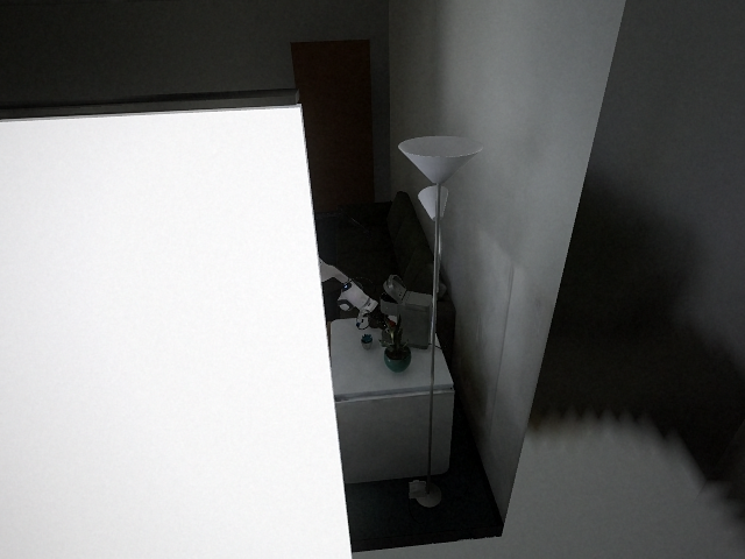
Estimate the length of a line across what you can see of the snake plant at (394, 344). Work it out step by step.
Real span ≈ 27.1 cm
Endpoints: (388, 321), (402, 372)
Apparent span = √((402 − 388)² + (372 − 321)²) = 53 px
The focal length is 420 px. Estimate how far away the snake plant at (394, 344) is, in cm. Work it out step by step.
Distance from the camera = focal length × real span / apparent span = 420 × 27.1 / 53 = 214.8 cm
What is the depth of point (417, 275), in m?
2.933
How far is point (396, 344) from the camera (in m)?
2.131
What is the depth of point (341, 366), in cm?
220.4
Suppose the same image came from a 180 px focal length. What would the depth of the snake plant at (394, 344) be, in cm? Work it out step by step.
Distance from the camera = focal length × real span / apparent span = 180 × 27.1 / 53 = 92.0 cm
